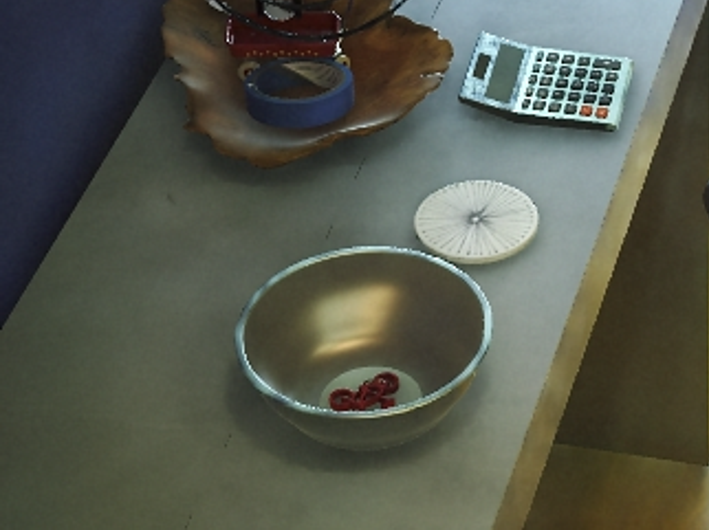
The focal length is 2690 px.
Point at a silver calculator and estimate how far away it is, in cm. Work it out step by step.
Location: (549, 89)
Opposite edges: (467, 72), (624, 100)
Apparent size = √((624 − 467)² + (100 − 72)²) = 159 px
Real size ≈ 14.2 cm
Distance = focal length × real size / apparent size = 2690 × 14.2 / 159 = 240.2 cm
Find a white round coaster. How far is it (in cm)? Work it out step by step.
Location: (489, 234)
Opposite edges: (413, 222), (539, 222)
Apparent size = 539 − 413 = 126 px
Real size ≈ 10.5 cm
Distance = focal length × real size / apparent size = 2690 × 10.5 / 126 = 224.2 cm
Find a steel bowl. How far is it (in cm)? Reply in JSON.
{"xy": [324, 297], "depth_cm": 212.5}
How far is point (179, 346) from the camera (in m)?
2.151
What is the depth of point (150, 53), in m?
2.479
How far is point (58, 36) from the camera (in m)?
2.242
